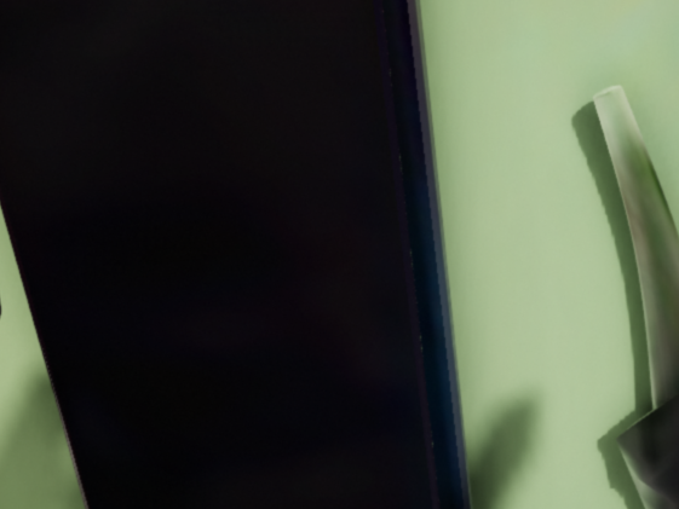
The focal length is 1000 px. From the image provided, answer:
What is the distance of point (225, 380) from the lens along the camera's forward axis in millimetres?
187

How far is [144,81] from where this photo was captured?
0.548ft

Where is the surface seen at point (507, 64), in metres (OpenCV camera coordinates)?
(0.029, -0.032, 0.169)

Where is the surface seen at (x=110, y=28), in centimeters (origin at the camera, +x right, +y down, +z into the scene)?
(-3.7, -3.6, 16.4)

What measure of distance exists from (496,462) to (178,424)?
6.4 cm

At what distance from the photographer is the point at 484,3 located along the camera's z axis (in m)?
0.165

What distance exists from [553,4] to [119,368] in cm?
10.2

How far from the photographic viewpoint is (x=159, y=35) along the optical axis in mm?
164

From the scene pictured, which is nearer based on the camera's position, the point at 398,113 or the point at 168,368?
the point at 398,113

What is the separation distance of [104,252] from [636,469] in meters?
0.106

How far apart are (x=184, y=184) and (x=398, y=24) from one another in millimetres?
45

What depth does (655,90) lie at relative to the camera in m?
0.168

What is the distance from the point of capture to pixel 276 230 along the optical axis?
0.175 meters

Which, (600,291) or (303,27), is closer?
(303,27)

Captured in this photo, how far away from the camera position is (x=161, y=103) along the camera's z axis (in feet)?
0.552

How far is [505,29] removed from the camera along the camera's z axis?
16.7cm
